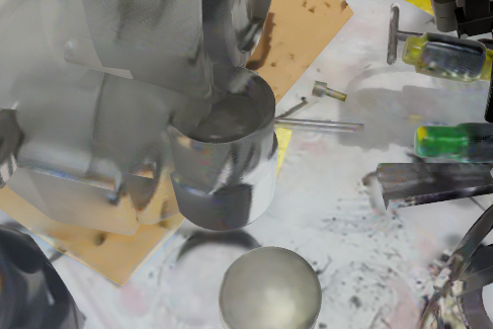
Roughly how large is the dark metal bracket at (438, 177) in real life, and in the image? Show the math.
Physical size ≈ 9.5 cm
Endpoints: (379, 187), (491, 169)
Apparent size = √((491 - 379)² + (187 - 169)²) = 113 px
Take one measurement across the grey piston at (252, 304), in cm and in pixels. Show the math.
Physical size ≈ 5.5 cm
Endpoints: (218, 293), (314, 325)
Apparent size = √((314 - 218)² + (325 - 293)²) = 101 px
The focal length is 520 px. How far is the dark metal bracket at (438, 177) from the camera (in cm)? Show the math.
Depth = focal length · physical size / apparent size = 520 · 9.5 / 113 = 43.7 cm
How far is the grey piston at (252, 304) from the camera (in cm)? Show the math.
Depth = focal length · physical size / apparent size = 520 · 5.5 / 101 = 28.3 cm
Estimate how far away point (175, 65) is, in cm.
26.2
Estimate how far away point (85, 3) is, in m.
0.240
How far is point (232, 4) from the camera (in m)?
0.318
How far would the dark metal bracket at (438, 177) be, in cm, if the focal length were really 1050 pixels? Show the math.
Depth = focal length · physical size / apparent size = 1050 · 9.5 / 113 = 88.3 cm
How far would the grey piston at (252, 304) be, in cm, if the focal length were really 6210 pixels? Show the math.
Depth = focal length · physical size / apparent size = 6210 · 5.5 / 101 = 338.2 cm
